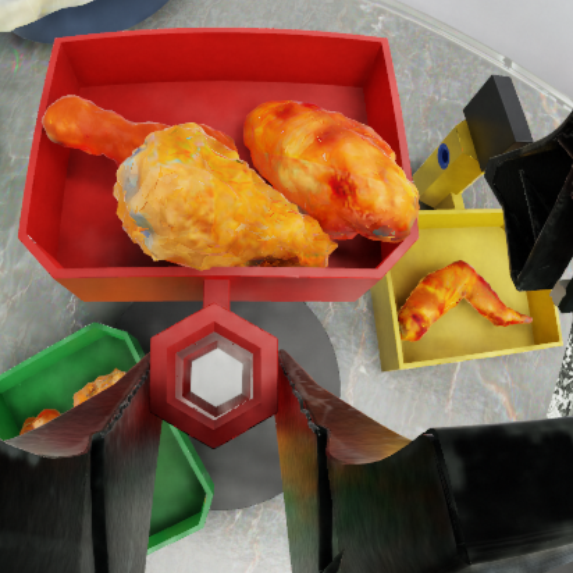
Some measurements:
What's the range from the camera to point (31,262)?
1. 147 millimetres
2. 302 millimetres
2. 302 millimetres
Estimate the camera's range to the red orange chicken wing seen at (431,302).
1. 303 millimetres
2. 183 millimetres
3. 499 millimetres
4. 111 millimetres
1. 303 millimetres
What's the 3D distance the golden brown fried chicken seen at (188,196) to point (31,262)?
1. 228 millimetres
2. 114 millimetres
1. 228 millimetres
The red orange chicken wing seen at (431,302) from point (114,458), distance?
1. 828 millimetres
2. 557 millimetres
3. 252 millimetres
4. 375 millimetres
3. 252 millimetres
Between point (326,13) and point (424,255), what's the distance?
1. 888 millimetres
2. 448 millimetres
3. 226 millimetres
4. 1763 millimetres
3. 226 millimetres
